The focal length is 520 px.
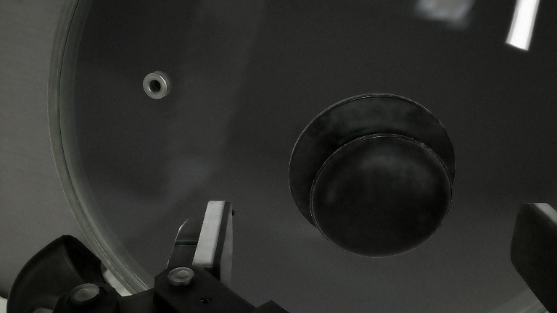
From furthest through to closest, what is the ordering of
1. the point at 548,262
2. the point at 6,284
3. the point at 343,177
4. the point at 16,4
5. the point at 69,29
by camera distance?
the point at 6,284, the point at 16,4, the point at 69,29, the point at 343,177, the point at 548,262

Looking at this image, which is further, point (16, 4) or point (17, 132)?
point (17, 132)

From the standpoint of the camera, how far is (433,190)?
16.3 centimetres

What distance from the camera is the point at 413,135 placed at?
176 millimetres

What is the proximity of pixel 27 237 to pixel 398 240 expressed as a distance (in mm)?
282

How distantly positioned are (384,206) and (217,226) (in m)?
0.057

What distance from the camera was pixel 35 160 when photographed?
32.9cm

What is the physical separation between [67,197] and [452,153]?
0.497ft

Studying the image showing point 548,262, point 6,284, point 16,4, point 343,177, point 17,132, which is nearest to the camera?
point 548,262

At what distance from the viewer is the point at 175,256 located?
0.415 ft

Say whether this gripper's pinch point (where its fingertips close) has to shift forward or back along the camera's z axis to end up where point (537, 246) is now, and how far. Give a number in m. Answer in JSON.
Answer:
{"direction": "back", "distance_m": 0.026}

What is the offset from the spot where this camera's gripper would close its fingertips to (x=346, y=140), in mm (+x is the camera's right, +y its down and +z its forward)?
(-5, -22, 7)

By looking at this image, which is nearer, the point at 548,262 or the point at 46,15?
the point at 548,262

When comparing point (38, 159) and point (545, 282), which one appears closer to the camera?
point (545, 282)

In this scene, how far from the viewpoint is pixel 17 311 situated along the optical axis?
0.791ft

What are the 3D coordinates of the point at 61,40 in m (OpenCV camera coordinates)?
(-0.078, -0.041, 0.185)

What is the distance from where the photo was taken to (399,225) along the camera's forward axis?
166 mm

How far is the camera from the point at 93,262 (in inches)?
9.97

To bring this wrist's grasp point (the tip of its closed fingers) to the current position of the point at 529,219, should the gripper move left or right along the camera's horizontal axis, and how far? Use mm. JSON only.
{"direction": "right", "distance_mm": 43}

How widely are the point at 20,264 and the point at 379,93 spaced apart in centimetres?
30.3

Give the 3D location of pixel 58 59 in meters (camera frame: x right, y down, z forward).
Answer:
(-0.080, -0.035, 0.188)

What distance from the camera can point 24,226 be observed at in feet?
1.149

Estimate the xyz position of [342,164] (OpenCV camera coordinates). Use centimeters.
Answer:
(2.0, 0.3, 16.0)

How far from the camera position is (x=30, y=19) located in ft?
0.958

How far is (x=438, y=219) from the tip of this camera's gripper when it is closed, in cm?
2.4

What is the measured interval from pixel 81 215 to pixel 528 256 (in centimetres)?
16.9
